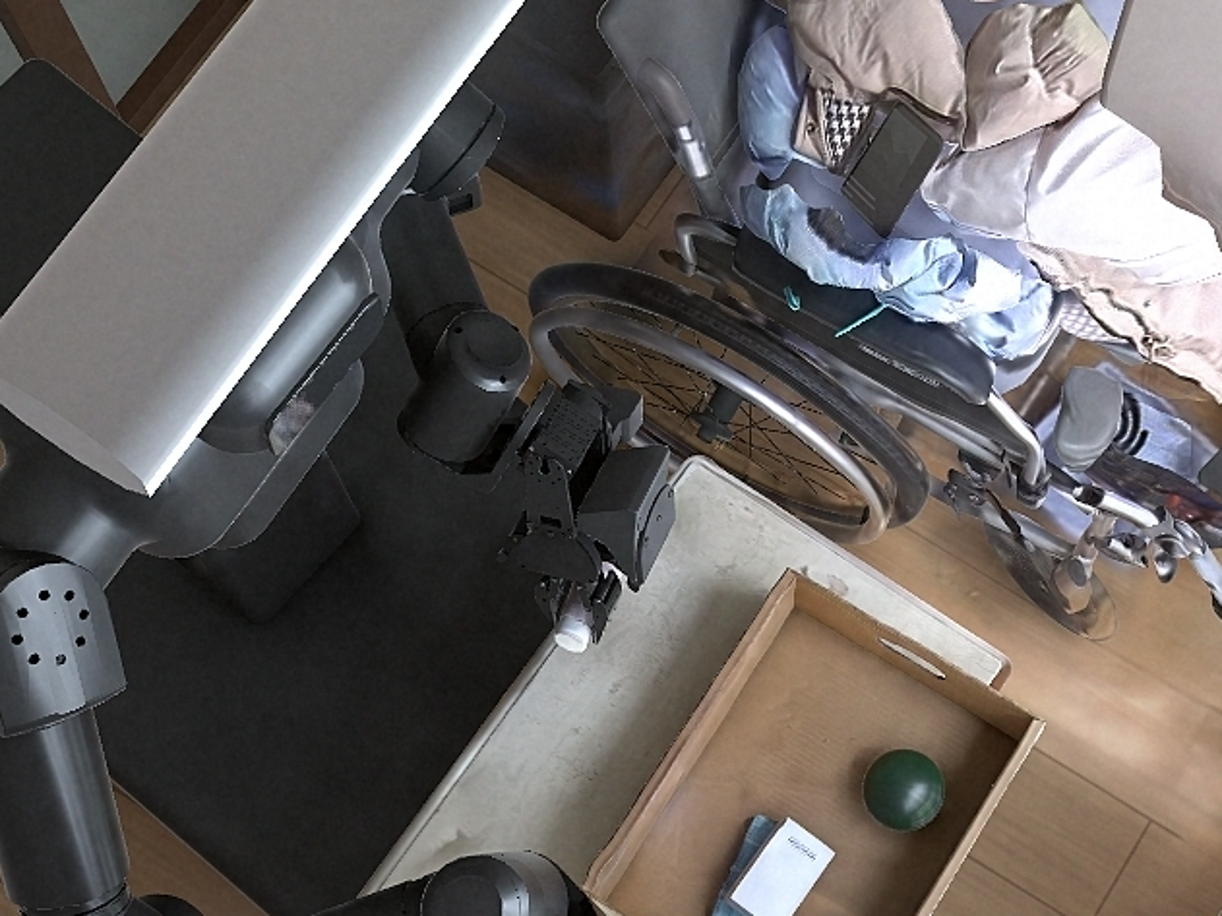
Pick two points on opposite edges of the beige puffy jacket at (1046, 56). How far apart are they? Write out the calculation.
Real size ≈ 13.4 cm
Opposite edges: (962, 90), (1105, 33)
Size in the image = sqrt((1105 - 962)^2 + (90 - 33)^2) = 154 px
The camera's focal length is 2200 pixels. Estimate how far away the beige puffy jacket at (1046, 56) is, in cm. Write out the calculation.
Depth = focal length * real size / size in the image = 2200 * 13.4 / 154 = 191.4 cm
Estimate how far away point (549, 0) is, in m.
2.321
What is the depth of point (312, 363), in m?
1.347
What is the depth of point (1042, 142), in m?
1.924
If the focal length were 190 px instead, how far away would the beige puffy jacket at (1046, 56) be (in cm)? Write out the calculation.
Depth = focal length * real size / size in the image = 190 * 13.4 / 154 = 16.5 cm
